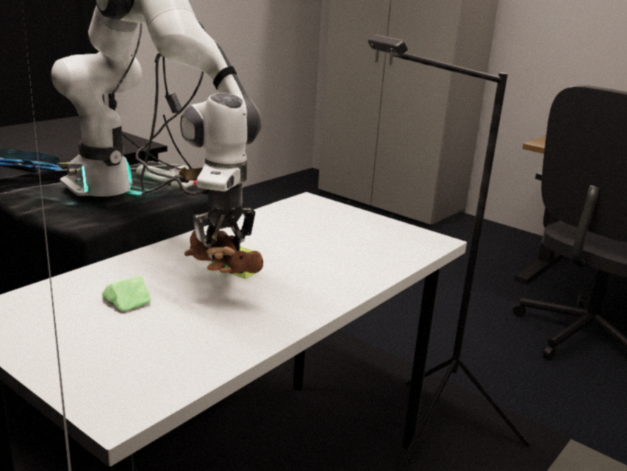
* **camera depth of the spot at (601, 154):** 8 ft
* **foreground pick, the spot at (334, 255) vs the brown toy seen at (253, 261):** The brown toy seen at (253, 261)
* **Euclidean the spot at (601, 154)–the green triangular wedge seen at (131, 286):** 6 ft
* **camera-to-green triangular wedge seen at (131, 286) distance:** 5 ft
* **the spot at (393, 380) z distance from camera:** 8 ft
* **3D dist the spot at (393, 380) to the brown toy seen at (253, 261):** 4 ft
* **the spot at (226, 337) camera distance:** 4 ft
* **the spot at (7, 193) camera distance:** 6 ft
